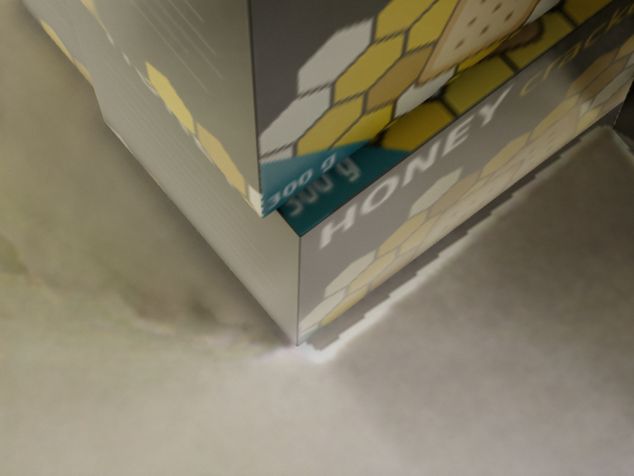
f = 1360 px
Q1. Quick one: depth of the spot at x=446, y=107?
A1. 31.8 centimetres

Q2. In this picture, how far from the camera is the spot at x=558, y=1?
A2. 32.5 centimetres

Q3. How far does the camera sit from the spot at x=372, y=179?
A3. 31.1 centimetres

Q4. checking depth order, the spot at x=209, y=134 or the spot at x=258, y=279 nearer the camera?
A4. The spot at x=209, y=134

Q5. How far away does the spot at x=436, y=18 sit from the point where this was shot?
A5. 27.7 centimetres

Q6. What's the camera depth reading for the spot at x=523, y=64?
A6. 32.2 centimetres

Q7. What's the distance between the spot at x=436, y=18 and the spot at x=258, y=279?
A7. 12.9 centimetres

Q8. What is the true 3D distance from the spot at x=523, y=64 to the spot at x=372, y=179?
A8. 4.7 centimetres

